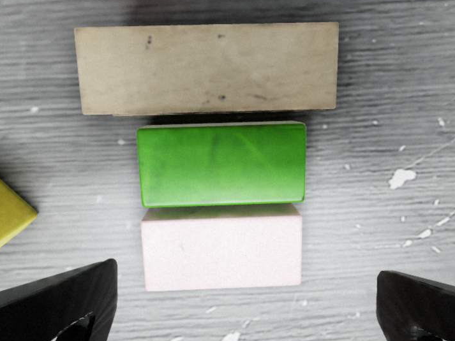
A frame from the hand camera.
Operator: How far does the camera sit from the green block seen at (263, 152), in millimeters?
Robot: 101 millimeters
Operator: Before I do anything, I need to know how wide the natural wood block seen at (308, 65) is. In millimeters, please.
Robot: 24 millimeters
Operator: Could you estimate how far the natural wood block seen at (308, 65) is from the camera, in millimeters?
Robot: 83 millimeters
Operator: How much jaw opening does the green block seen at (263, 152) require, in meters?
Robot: 0.030 meters
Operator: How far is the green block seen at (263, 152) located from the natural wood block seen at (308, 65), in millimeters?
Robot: 33 millimeters
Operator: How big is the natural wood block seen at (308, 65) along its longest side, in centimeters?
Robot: 7.5 centimeters
